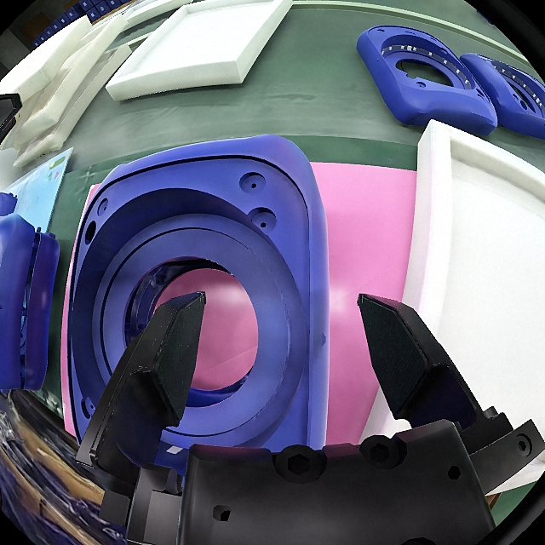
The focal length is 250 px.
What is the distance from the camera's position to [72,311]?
0.413ft

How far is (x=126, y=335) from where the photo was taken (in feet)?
0.65

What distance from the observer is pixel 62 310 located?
0.845 feet

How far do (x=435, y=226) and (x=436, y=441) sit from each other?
185 mm

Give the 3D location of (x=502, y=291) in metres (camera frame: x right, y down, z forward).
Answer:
(0.219, 0.018, 0.164)

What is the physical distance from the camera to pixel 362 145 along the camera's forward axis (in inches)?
9.25

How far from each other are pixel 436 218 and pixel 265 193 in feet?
0.46

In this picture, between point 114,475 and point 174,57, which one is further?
point 174,57

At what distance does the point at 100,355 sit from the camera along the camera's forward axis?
5.43 inches

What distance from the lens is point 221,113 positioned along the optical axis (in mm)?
291

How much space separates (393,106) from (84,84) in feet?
2.41

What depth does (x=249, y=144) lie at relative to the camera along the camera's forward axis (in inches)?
4.69

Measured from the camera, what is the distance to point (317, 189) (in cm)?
12.4

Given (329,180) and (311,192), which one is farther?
(329,180)

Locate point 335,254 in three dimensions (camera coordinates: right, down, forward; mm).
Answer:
(56, -16, 215)

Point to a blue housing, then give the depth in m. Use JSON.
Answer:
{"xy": [412, 108], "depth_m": 0.210}

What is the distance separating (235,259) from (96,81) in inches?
25.57

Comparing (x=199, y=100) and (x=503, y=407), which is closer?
(x=503, y=407)

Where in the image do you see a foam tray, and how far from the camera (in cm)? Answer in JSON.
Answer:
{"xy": [192, 55], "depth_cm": 30.3}
